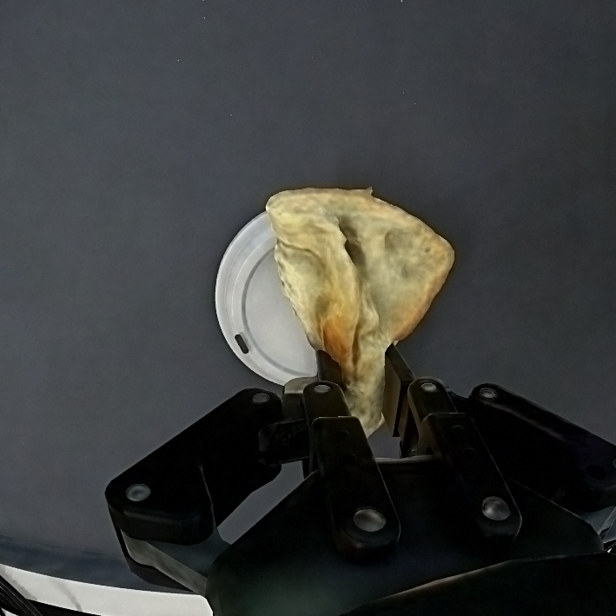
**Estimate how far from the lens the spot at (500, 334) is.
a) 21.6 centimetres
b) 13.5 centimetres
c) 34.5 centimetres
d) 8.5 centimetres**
a)

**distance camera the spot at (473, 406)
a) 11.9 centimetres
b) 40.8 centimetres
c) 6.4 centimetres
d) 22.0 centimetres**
a)

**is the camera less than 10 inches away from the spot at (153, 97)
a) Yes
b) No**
a)

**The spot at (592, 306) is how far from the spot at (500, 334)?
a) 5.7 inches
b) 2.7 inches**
b)

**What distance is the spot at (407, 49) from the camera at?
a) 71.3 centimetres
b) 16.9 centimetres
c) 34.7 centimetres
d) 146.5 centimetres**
b)

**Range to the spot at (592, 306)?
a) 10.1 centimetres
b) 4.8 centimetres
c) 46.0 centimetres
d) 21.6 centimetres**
d)

